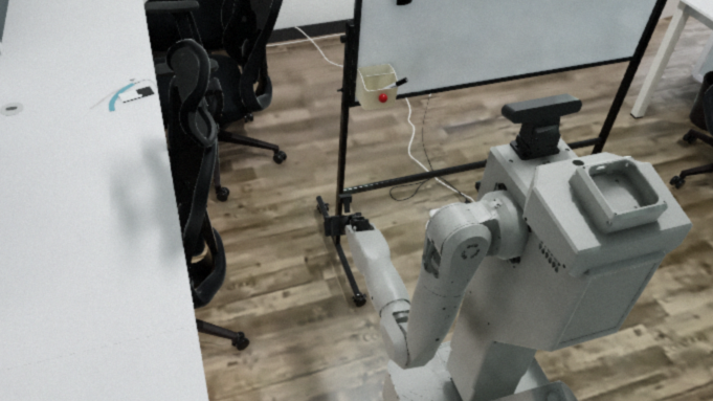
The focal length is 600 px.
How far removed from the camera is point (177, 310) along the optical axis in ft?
5.184

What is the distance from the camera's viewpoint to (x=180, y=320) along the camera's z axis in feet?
5.115

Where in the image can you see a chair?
(193, 81)

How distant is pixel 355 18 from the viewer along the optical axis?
1.858 m

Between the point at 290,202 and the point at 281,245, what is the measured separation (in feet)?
0.887

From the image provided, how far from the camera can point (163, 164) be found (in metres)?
1.961

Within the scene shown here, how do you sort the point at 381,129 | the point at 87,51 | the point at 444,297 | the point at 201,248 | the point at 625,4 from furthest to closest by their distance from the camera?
the point at 381,129 → the point at 87,51 → the point at 625,4 → the point at 201,248 → the point at 444,297

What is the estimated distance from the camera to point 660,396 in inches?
91.62

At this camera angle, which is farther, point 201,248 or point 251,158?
point 251,158

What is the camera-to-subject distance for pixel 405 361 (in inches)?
62.87

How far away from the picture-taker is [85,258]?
1.676m

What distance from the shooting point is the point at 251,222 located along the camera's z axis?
2.801m

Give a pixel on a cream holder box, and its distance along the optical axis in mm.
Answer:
(381, 97), 1966 mm

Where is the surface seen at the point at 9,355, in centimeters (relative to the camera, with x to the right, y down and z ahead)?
(-84.3, 37.6, 145.7)

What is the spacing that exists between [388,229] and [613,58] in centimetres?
118.5

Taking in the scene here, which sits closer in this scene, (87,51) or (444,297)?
(444,297)

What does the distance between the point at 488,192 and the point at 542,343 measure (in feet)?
1.179

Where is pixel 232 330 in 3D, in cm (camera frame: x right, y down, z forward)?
(-49.0, 51.1, 240.0)

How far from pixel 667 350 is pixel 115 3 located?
2.775m
